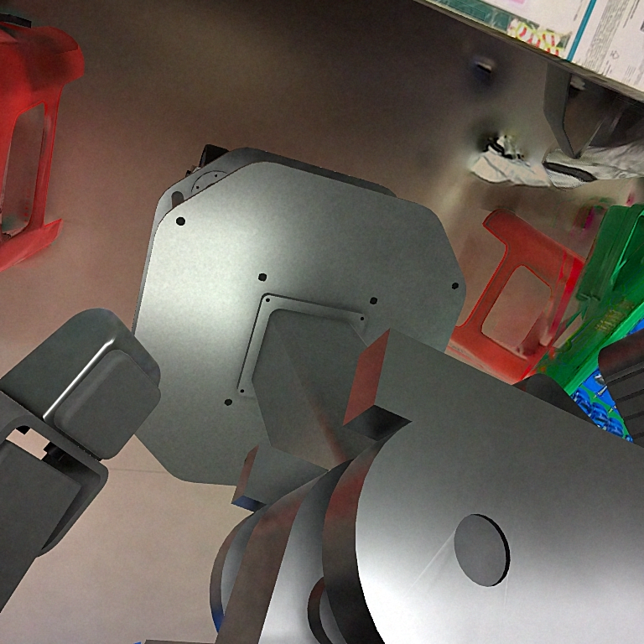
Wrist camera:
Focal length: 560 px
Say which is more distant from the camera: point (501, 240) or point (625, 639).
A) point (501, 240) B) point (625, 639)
A) point (501, 240)
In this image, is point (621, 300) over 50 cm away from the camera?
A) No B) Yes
B) Yes
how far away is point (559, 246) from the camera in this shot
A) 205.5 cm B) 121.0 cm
B) 121.0 cm
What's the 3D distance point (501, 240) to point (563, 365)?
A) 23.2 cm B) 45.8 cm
B) 45.8 cm
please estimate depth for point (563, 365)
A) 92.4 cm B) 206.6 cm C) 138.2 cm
A) 92.4 cm
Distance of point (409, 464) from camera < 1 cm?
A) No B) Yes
A) No
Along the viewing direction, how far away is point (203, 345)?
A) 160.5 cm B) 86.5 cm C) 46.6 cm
B) 86.5 cm
